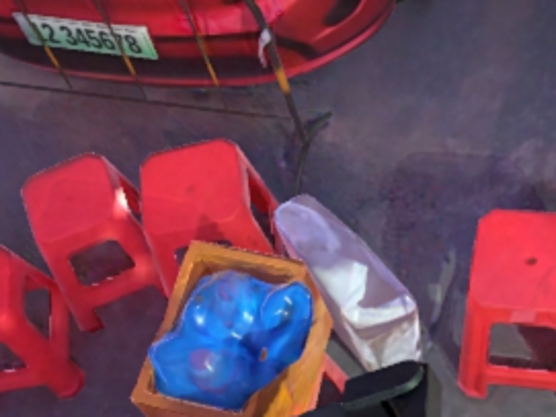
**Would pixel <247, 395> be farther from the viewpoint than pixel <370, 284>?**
no

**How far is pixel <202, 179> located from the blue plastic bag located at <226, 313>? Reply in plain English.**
Somewhere around 0.77 metres.

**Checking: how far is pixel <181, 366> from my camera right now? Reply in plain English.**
Roughly 2.36 metres from the viewpoint.

